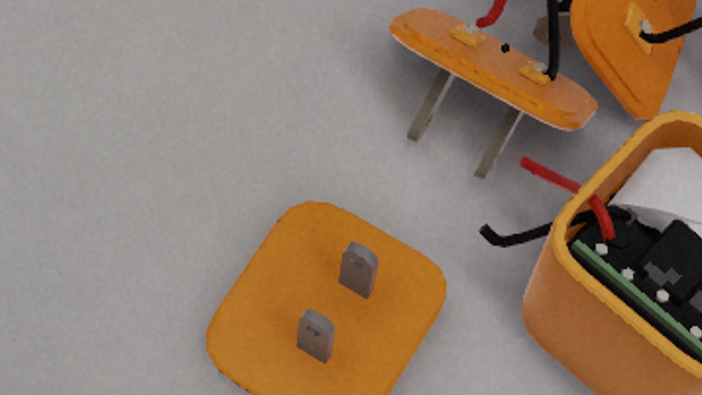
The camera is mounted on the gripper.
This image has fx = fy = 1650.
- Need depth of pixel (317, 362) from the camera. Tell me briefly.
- Depth: 0.255 m.
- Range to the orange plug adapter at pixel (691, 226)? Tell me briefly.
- About 0.237 m from the camera.
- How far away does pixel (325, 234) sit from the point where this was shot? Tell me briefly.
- Roughly 0.263 m.
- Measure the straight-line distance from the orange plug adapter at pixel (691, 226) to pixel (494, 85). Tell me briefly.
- Roughly 0.037 m.
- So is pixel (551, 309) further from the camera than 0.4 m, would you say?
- no
